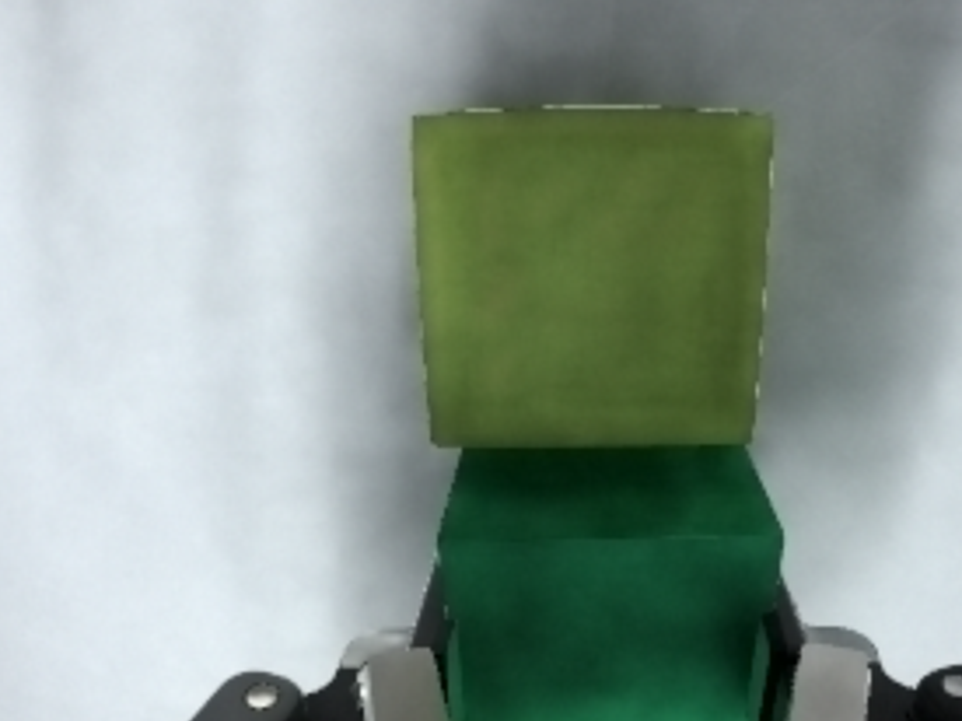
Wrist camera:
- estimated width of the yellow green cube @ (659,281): 54 millimeters
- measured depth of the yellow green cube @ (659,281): 119 millimeters
